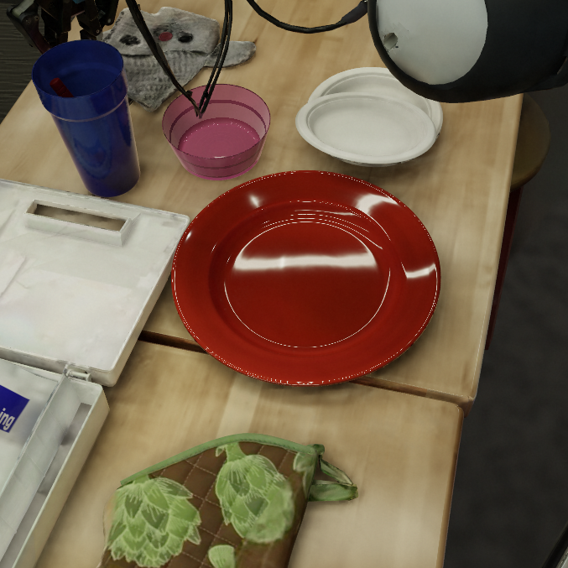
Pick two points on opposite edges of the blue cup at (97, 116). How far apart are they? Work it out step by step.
Real span ≈ 16.4 cm
Edge pixels: (66, 41), (128, 191)
Apparent span = sqrt((128 - 66)^2 + (191 - 41)^2) = 162 px
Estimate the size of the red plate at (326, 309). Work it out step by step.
Real span ≈ 25.9 cm
Edge pixels: (171, 278), (441, 278)
Apparent span = 441 - 171 = 270 px
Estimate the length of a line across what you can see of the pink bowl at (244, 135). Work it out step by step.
Real span ≈ 11.7 cm
Edge pixels: (171, 146), (270, 117)
Apparent span = sqrt((270 - 171)^2 + (146 - 117)^2) = 103 px
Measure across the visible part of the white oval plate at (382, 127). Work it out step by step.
Real span ≈ 15.3 cm
Edge pixels: (296, 127), (435, 127)
Apparent span = 435 - 296 = 139 px
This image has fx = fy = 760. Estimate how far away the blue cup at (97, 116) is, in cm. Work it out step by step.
Depth = focal length * real span / apparent span = 760 * 16.4 / 162 = 76.9 cm
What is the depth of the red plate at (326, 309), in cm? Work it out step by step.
Depth = focal length * real span / apparent span = 760 * 25.9 / 270 = 72.9 cm
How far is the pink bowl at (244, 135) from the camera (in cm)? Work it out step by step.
Depth = focal length * real span / apparent span = 760 * 11.7 / 103 = 86.3 cm
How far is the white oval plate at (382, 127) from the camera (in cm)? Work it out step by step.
Depth = focal length * real span / apparent span = 760 * 15.3 / 139 = 83.7 cm
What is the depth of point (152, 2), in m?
1.042
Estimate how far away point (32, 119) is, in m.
0.911
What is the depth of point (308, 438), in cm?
66.1
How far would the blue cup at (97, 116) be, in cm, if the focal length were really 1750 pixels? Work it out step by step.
Depth = focal length * real span / apparent span = 1750 * 16.4 / 162 = 177.2 cm
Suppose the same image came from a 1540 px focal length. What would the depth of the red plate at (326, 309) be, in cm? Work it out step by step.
Depth = focal length * real span / apparent span = 1540 * 25.9 / 270 = 147.7 cm
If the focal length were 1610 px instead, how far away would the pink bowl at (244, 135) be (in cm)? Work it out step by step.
Depth = focal length * real span / apparent span = 1610 * 11.7 / 103 = 182.9 cm
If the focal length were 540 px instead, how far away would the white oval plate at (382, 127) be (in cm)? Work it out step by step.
Depth = focal length * real span / apparent span = 540 * 15.3 / 139 = 59.4 cm
